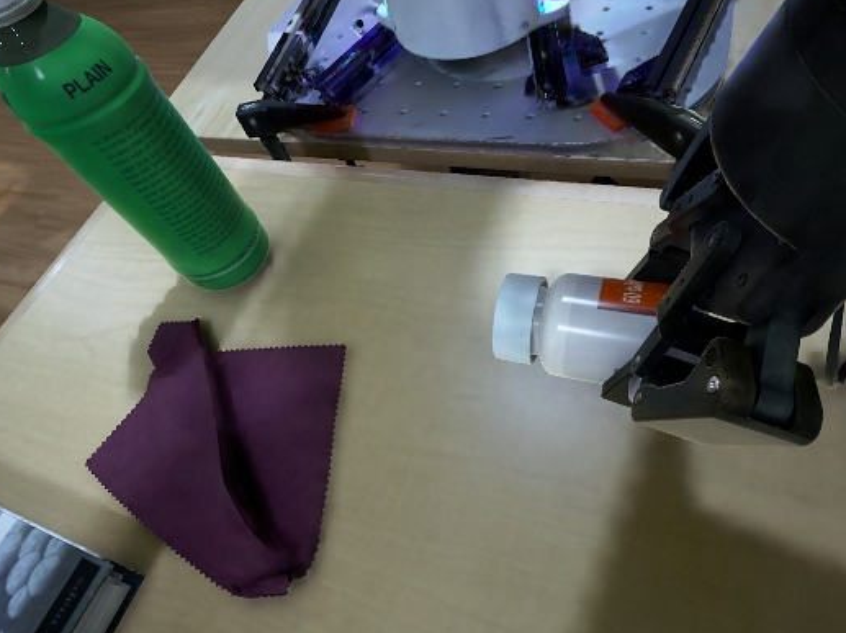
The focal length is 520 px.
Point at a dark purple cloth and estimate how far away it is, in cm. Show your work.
Position in the image: (211, 424)
Edge pixels: (191, 565), (230, 350)
Size in the image = √((230 − 191)² + (565 − 350)²) = 219 px
True size ≈ 12.8 cm
Distance from the camera = focal length × true size / size in the image = 520 × 12.8 / 219 = 30.4 cm
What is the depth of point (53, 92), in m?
0.24
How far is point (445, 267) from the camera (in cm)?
34.4
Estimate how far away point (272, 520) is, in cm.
27.5
